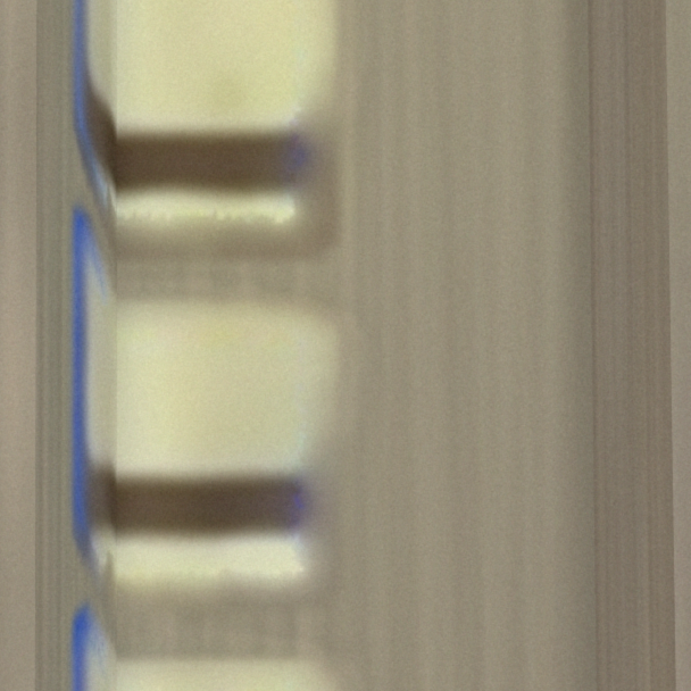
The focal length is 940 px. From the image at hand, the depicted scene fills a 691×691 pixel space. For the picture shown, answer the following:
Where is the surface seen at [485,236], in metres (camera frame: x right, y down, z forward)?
(0.018, -0.014, 0.121)

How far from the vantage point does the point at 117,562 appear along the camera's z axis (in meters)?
0.12

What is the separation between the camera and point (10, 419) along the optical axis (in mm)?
89

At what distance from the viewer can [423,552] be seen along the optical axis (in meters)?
0.12

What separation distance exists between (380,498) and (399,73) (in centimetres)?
5.5

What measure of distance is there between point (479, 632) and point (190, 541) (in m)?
0.04

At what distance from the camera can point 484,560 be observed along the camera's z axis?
0.396 feet

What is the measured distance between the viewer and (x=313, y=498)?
121mm

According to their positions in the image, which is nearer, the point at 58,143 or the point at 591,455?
the point at 58,143

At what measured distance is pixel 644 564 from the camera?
0.10 m

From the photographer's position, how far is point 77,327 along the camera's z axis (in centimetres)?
10.5

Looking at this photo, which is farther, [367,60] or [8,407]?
[367,60]

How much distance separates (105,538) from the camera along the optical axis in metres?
0.12

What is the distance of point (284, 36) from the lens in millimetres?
121

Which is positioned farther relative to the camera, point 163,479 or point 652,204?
point 163,479

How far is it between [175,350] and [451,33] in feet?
0.18

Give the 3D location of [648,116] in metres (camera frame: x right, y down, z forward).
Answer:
(0.031, -0.024, 0.096)

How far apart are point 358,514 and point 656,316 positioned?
4.7 cm

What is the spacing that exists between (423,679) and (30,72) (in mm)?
86

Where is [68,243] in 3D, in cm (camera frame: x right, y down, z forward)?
(-3.0, -1.1, 10.1)

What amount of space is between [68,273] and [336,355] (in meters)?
0.04
